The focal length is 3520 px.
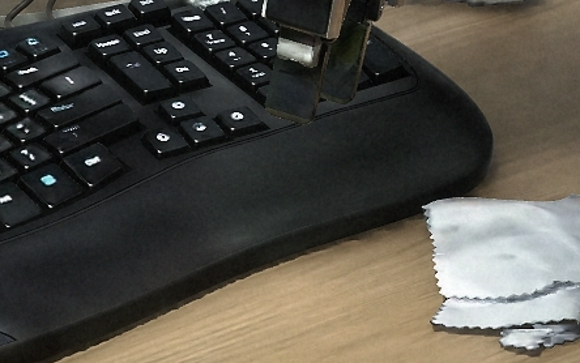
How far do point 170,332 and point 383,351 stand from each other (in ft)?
0.315

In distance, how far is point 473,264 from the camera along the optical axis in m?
1.555

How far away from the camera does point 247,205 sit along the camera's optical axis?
5.221ft

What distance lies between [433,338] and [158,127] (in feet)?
0.645

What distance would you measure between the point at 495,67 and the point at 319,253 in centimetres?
21.9

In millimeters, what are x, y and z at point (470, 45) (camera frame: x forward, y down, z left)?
(1800, -70, -93)

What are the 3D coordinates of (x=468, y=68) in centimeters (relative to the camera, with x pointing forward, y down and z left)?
(177.3, -5.7, -9.0)

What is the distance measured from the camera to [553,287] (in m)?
1.537

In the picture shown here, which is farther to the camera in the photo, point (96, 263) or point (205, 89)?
point (205, 89)

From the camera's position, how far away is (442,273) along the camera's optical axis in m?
1.552

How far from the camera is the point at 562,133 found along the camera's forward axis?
1.697 m

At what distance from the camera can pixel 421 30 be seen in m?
1.820

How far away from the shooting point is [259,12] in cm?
172.4

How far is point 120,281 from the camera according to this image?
1538 millimetres

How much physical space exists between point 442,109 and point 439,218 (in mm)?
93
